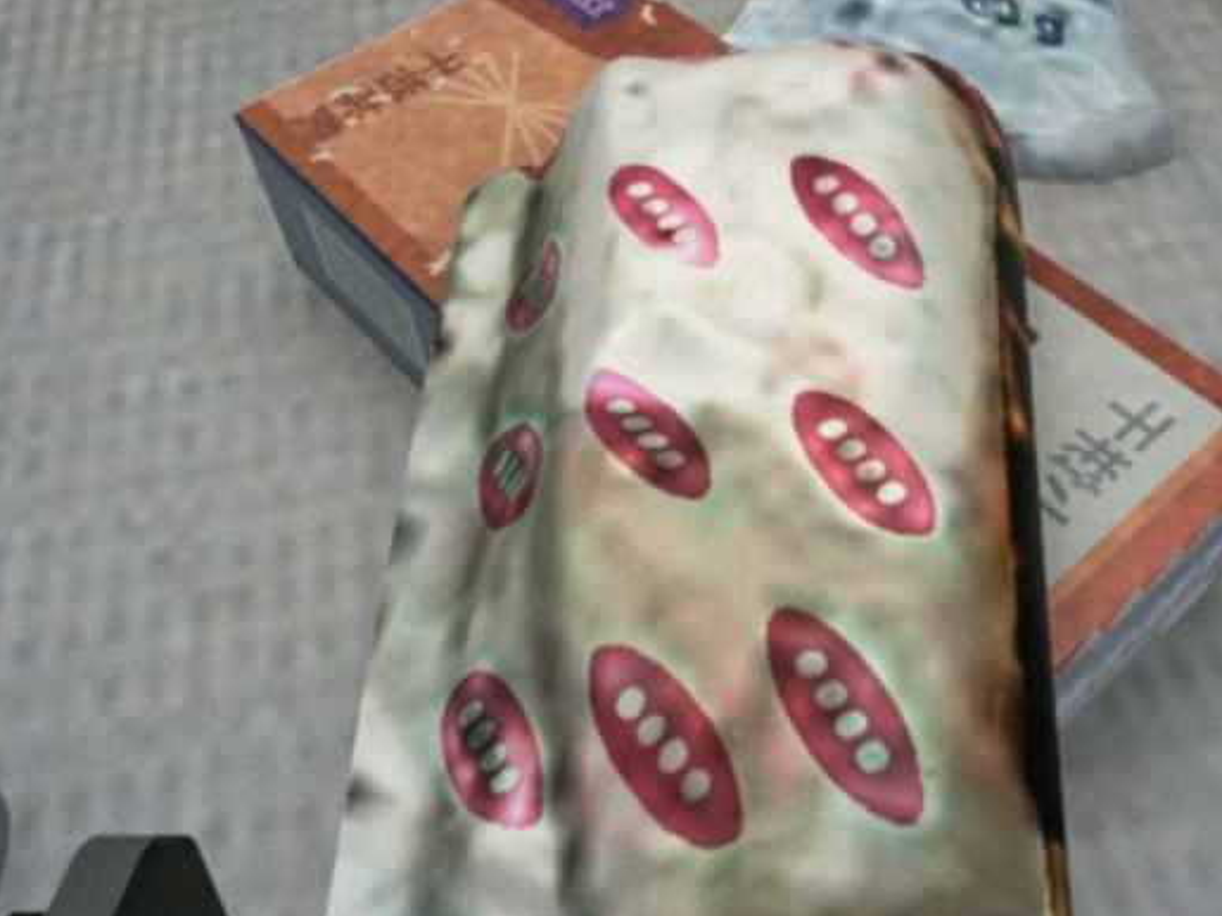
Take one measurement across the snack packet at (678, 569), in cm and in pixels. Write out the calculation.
Real size ≈ 9.6 cm
Endpoints: (382, 591), (1043, 542)
Size in pixels = √((1043 - 382)² + (591 - 542)²) = 663 px
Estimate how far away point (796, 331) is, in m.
0.180
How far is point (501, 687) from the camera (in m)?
0.164
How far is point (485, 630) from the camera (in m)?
0.170
